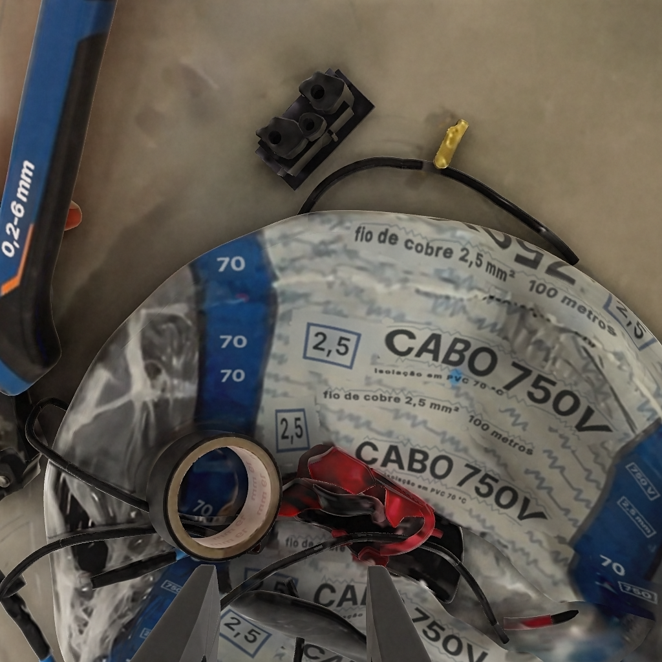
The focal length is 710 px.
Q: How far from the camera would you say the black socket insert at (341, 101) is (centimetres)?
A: 22.6 centimeters.
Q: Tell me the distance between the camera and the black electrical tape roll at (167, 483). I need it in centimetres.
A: 21.6 centimeters.
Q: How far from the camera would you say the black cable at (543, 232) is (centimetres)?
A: 24.4 centimeters.
